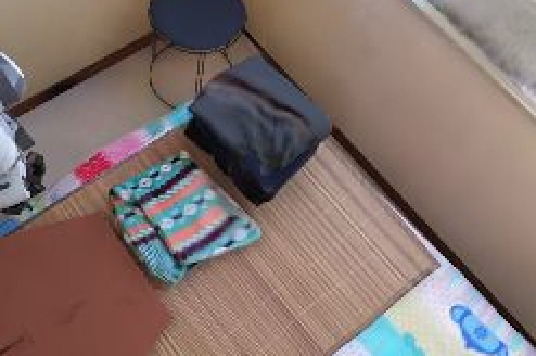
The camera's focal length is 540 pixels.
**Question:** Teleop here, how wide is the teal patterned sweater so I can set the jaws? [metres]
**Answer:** About 0.28 m

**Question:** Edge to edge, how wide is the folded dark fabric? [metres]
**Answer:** About 0.31 m

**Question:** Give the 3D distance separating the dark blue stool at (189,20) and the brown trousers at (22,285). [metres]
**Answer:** About 1.04 m

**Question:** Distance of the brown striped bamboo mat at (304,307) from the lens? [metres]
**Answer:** About 1.37 m

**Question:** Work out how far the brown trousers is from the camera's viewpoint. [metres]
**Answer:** About 1.30 m

